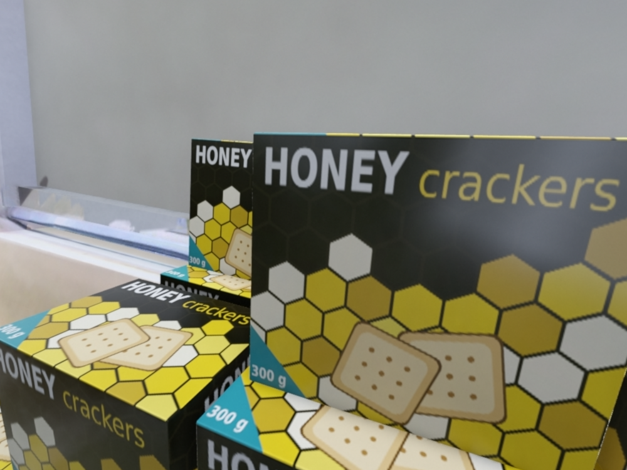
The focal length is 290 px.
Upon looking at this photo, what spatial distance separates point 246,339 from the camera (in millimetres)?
180

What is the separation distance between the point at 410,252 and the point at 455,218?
0.066 feet

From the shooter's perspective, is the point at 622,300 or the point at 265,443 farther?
the point at 265,443

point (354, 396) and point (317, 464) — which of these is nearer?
point (317, 464)

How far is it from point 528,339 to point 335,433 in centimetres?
8.5

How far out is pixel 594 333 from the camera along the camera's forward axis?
0.10 meters

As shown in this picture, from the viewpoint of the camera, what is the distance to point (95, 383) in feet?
0.45

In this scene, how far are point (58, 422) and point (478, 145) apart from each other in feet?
0.79

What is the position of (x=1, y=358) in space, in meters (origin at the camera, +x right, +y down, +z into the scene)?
(-0.181, 0.072, 0.167)

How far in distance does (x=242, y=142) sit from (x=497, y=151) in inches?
8.04

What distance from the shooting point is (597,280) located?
0.310ft

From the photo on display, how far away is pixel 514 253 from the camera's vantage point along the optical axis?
0.331 ft

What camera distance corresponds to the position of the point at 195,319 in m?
0.20

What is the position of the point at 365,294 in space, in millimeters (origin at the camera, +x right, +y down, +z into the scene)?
(22, 25, 122)

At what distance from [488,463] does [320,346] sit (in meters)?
0.08

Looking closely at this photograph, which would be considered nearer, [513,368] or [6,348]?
[513,368]

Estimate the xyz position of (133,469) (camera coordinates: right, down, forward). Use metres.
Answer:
(-0.086, 0.111, 0.137)

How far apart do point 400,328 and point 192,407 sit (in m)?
0.10

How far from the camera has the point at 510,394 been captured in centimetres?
11.0

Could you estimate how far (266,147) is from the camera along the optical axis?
0.12 meters

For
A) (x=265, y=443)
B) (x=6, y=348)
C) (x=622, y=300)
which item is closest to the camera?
(x=622, y=300)

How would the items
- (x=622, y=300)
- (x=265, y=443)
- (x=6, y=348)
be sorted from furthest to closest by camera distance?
(x=6, y=348)
(x=265, y=443)
(x=622, y=300)

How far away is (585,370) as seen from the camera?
10.0 centimetres
